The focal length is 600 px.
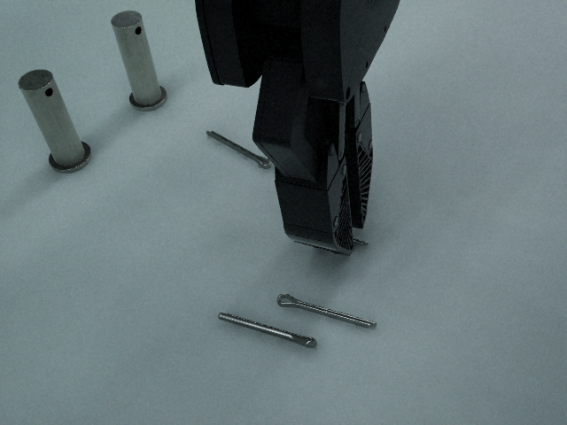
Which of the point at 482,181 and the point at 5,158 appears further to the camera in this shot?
the point at 5,158

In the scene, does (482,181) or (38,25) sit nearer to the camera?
(482,181)

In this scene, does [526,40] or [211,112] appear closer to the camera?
[211,112]

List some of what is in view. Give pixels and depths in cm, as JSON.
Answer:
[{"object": "cotter pin", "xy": [260, 328], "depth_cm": 30.4}]

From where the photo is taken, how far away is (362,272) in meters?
0.328

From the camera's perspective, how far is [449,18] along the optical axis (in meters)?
0.473

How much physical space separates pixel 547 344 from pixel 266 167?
0.614 feet

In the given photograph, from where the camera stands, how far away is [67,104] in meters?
0.427

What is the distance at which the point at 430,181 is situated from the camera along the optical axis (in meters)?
0.367

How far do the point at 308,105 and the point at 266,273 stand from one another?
0.125 m

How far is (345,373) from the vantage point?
29.1 centimetres

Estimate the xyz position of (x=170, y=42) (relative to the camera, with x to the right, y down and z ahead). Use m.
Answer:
(-0.088, -0.132, 0.469)

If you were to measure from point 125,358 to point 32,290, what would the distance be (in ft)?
0.234

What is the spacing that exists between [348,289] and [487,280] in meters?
0.074

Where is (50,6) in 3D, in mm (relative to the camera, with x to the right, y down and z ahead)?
(-197, -175, 510)

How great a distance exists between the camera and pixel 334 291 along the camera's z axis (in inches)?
12.62

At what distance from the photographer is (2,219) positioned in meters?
0.363

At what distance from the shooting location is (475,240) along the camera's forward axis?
1.108 feet
